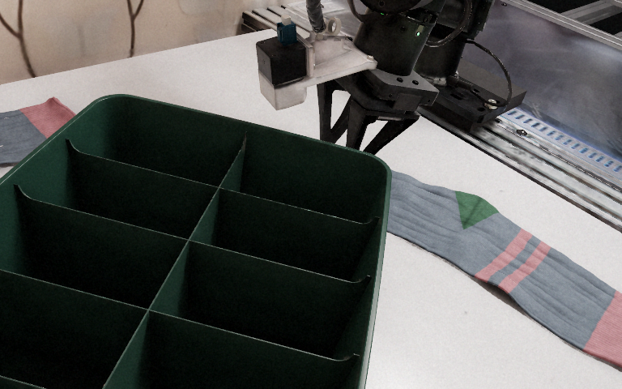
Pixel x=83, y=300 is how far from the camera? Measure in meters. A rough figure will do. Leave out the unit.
0.30
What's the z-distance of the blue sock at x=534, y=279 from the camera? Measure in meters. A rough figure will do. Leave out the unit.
0.47
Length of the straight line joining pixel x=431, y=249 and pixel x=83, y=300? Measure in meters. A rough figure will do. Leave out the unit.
0.29
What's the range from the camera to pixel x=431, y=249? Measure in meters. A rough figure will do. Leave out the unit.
0.47
